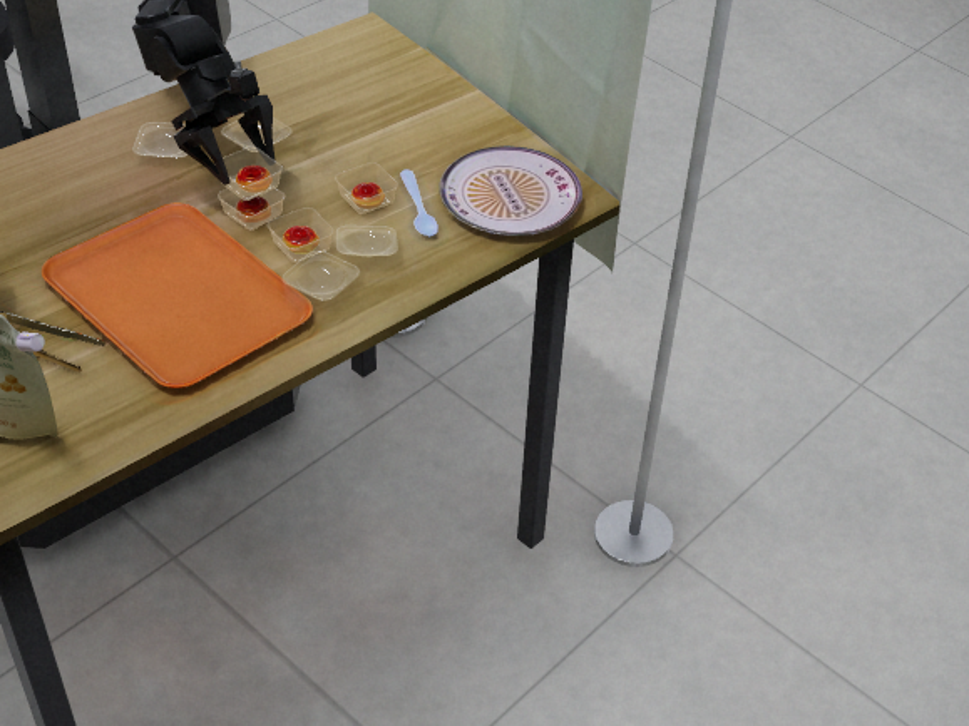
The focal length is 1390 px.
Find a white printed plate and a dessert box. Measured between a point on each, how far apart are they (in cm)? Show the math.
White printed plate: at (479, 188), depth ≈ 193.7 cm
Dessert box: at (253, 159), depth ≈ 183.6 cm
Gap in the image plane ≈ 28.7 cm
Depth gap = 193.7 - 183.6 = 10.1 cm
Total distance = sqrt(gap in the image plane^2 + depth gap^2) = sqrt(28.7^2 + 10.1^2) = 30.4 cm
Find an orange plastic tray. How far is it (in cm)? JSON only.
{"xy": [235, 301], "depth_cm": 172.2}
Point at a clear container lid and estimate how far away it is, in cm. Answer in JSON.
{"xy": [318, 266], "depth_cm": 177.7}
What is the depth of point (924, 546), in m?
2.52
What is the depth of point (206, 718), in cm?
211.9
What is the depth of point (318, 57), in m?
2.13
